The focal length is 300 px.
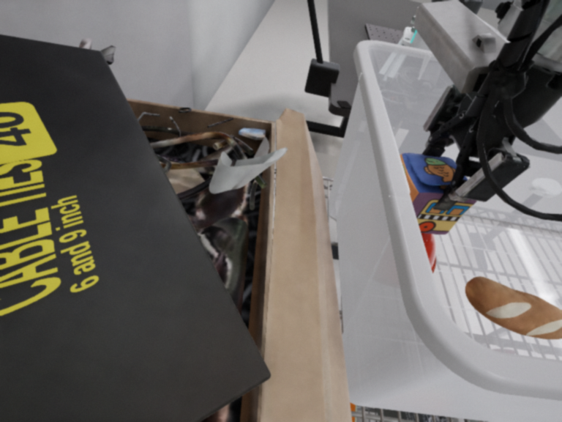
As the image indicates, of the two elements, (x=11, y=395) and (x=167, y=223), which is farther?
(x=167, y=223)

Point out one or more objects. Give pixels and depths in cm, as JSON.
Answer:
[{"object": "curled whitish strip", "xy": [228, 178], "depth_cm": 18.5}, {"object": "brown bread loaf", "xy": [547, 316], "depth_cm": 38.3}]

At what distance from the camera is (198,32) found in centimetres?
156.4

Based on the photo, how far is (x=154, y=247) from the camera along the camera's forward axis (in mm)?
147

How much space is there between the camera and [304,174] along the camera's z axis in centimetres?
28.1

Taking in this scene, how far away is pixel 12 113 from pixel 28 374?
13.2cm

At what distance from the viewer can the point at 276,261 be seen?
19.8 cm

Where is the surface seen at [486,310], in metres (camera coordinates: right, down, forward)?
(0.274, 0.132, 0.401)

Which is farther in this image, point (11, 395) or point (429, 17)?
point (429, 17)

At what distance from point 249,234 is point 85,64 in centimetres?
17.1

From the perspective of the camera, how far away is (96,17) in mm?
828

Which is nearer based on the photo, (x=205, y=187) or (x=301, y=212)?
(x=205, y=187)

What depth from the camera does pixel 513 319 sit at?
38.7 centimetres

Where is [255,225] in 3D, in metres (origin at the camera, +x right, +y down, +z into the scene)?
(-0.023, 0.013, 0.269)

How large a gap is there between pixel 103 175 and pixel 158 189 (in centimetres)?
2.8

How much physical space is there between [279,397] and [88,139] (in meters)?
0.173

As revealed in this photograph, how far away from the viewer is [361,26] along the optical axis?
111.0 centimetres

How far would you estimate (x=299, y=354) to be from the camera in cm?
17.1
